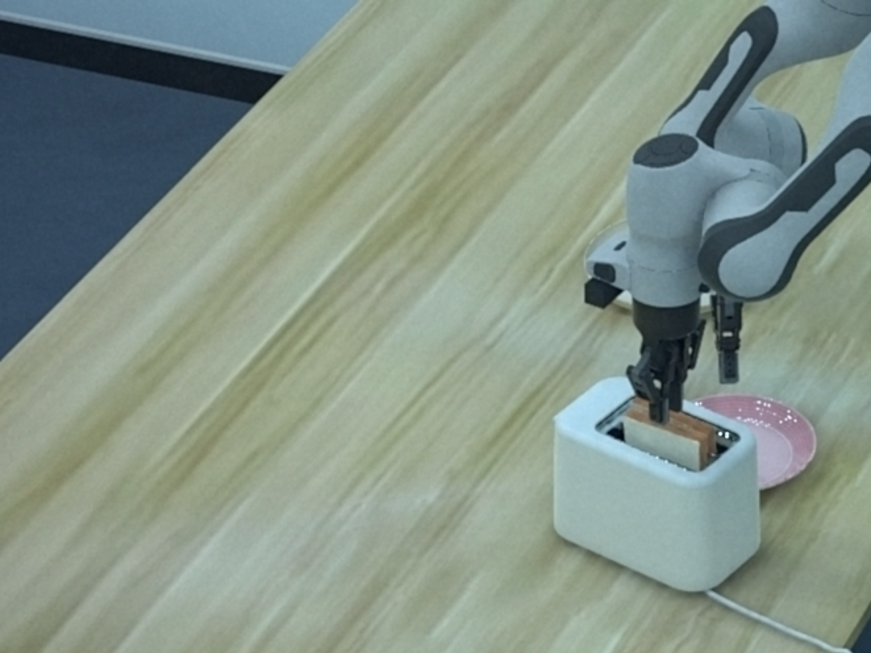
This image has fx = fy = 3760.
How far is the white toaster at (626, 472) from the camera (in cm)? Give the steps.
Real size ≈ 25.0 cm
Opposite edges: (555, 442), (758, 527)
Size in pixels = √((758 − 555)² + (527 − 442)²) = 220 px
Depth = focal length × real size / size in pixels = 3760 × 25.0 / 220 = 427.3 cm
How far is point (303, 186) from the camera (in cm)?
497.4
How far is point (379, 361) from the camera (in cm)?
463.7
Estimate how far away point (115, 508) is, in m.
4.41
